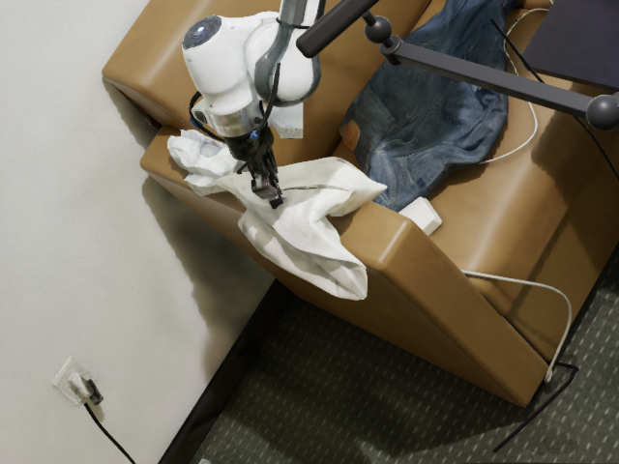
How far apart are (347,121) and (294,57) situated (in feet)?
2.55

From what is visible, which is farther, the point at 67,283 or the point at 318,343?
the point at 318,343

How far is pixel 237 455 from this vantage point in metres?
2.87

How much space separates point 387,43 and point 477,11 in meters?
0.99

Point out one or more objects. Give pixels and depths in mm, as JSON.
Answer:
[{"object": "white cloth", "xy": [313, 253], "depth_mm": 2003}]

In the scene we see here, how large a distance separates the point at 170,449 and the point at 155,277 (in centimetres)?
45.5

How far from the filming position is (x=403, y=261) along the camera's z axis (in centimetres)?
204.3

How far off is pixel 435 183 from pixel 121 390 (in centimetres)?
91.8

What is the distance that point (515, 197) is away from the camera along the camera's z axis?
2257mm

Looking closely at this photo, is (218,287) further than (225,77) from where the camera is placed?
Yes

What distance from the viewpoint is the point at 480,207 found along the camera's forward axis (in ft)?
7.44

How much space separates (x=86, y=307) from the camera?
2.59m

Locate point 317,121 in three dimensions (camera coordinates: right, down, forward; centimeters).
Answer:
(1.7, -23.4, 254.6)

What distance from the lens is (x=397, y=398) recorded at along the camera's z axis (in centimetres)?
271.3

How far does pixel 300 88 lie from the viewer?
176.7 cm

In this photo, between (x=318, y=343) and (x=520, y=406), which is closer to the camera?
(x=520, y=406)

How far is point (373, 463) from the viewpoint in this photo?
8.739ft

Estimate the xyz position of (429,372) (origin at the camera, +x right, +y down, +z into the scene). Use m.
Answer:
(0.269, 0.315, 2.698)
